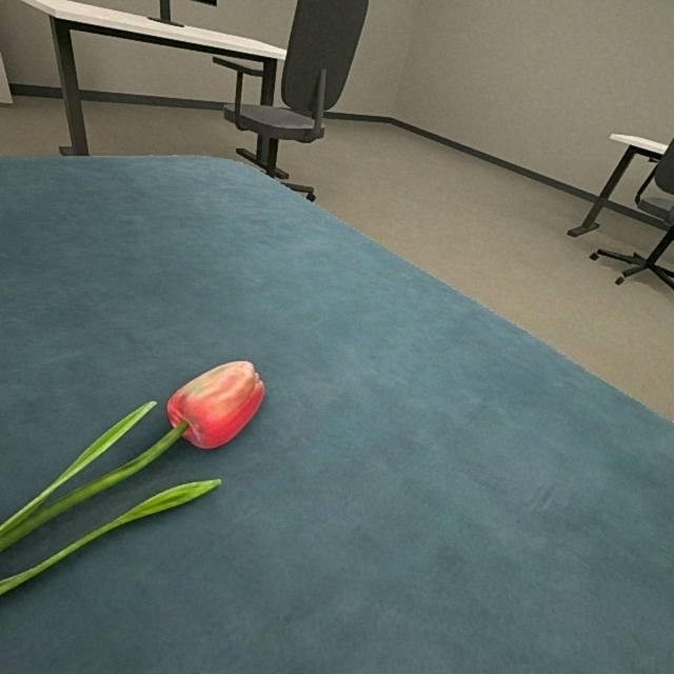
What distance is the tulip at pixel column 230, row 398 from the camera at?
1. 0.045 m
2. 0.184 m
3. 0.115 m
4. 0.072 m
2. 0.184 m
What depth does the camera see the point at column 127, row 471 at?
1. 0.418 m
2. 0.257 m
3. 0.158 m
3. 0.158 m
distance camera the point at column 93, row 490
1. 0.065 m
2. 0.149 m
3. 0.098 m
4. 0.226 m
2. 0.149 m
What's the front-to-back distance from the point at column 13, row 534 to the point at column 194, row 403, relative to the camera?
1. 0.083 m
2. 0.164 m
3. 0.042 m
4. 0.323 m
3. 0.042 m
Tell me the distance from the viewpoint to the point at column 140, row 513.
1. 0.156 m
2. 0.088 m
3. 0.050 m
1. 0.156 m
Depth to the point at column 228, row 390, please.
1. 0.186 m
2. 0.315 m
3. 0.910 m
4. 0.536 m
1. 0.186 m
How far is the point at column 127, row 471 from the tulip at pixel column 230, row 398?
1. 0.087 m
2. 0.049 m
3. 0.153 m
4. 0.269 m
2. 0.049 m
